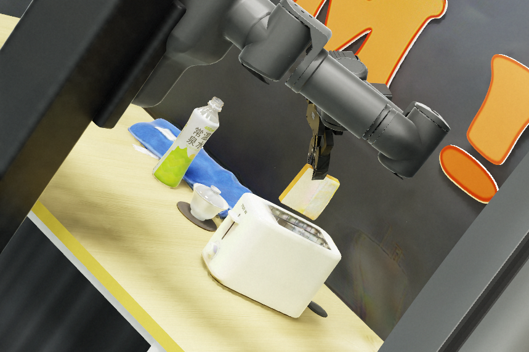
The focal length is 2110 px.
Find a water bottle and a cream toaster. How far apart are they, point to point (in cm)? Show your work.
Water bottle: pixel (184, 143), depth ≈ 445.7 cm
Cream toaster: pixel (292, 270), depth ≈ 418.6 cm
Difference across the image ≈ 34.7 cm
Depth difference = 445.7 − 418.6 = 27.1 cm
Straight-line distance = √(difference across the image² + depth difference²) = √(34.7² + 27.1²) = 44.0 cm
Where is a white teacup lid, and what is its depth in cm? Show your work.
Location: (213, 199)
Opposite edges: (199, 185), (223, 201)
Apparent span = √((223 − 199)² + (201 − 185)²) = 29 px
Actual span ≈ 6.0 cm
Depth = focal length × actual span / apparent span = 2110 × 6.0 / 29 = 436.6 cm
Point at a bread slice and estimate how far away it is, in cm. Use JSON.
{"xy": [302, 188], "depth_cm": 417.2}
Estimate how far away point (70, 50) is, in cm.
359.9
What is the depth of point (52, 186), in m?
4.068
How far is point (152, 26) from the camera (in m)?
3.694
